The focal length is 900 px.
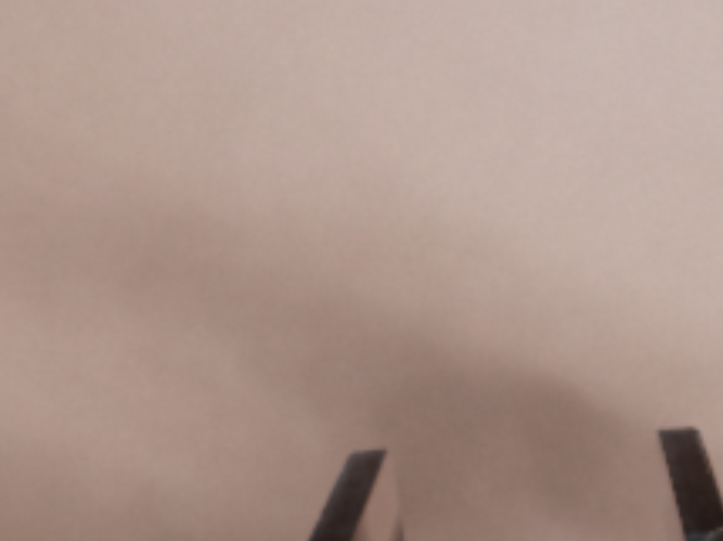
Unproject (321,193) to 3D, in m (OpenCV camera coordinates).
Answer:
(-0.009, -0.022, 0.268)

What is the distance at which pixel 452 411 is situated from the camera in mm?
260

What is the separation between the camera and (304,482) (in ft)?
0.91

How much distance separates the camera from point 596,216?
0.24 m

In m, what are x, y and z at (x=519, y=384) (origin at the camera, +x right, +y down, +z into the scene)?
(0.046, 0.033, 0.252)

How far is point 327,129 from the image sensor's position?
0.870 feet

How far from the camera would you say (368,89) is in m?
0.26

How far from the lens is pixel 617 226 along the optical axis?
0.24m

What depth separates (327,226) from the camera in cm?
26.8

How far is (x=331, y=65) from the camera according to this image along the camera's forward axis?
263 mm

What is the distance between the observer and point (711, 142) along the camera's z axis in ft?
0.75

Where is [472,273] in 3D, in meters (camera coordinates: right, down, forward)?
(0.033, 0.001, 0.254)
